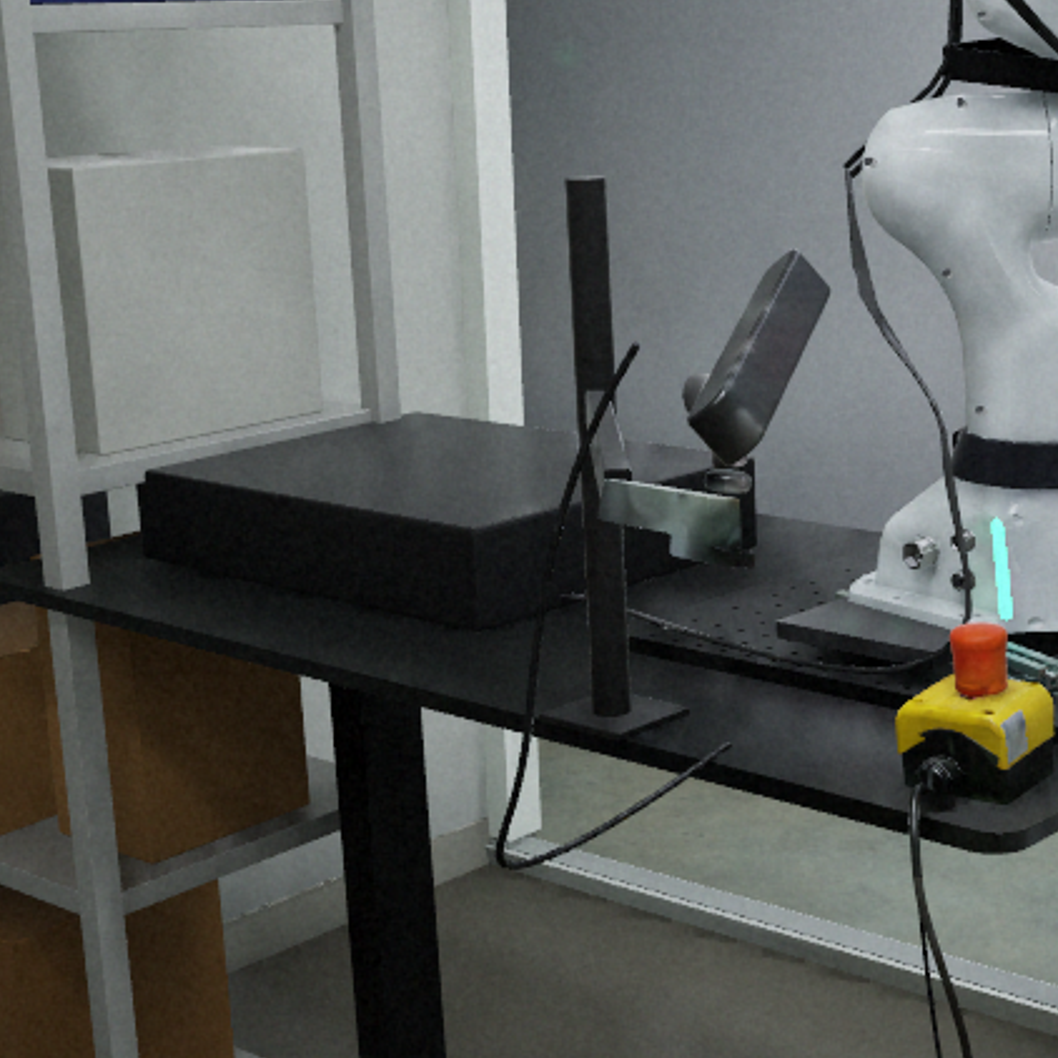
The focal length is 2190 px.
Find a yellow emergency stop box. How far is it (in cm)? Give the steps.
Location: (1006, 735)
Edges: (895, 732), (1052, 746)
Size in pixels = √((1052 - 895)² + (746 - 732)²) = 158 px
True size ≈ 10.5 cm
Distance = focal length · true size / size in pixels = 2190 · 10.5 / 158 = 145.5 cm
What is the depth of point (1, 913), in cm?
240.8
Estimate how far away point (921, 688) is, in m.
1.585
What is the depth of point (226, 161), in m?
2.161
